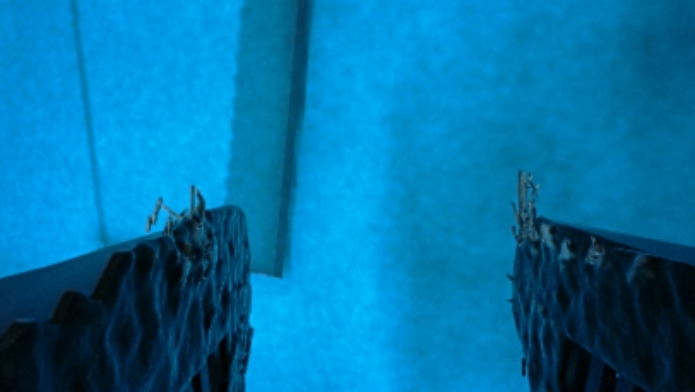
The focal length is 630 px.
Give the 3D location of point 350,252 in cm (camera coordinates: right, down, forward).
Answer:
(0.1, 1.3, 14.1)

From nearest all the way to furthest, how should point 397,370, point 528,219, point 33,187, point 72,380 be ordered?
point 72,380 < point 528,219 < point 397,370 < point 33,187

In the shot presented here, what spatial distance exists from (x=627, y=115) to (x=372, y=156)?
0.164 feet

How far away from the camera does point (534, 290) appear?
0.074 meters

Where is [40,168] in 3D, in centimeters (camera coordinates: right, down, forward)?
(-8.3, -0.7, 16.8)

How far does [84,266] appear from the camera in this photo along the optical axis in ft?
0.141

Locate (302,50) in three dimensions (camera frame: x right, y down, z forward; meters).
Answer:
(-0.010, -0.031, 0.133)

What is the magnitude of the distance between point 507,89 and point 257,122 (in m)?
0.054

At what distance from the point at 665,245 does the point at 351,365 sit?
0.339 ft

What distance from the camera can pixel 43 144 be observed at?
0.166m

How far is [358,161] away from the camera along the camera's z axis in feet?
0.445

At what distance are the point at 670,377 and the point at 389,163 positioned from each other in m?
0.091

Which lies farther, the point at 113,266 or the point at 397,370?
the point at 397,370

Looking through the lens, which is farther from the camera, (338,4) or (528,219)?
(338,4)

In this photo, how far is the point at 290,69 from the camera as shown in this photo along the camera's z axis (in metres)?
0.133

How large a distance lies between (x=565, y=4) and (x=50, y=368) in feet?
0.359

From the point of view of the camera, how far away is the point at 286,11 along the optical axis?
130 millimetres

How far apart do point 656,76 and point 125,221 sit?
0.409 ft

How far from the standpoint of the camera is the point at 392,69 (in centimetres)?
12.8

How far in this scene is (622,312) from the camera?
0.052 m

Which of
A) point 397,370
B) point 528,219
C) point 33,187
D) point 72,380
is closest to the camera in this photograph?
point 72,380

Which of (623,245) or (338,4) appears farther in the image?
(338,4)

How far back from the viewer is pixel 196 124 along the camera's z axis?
0.145 meters
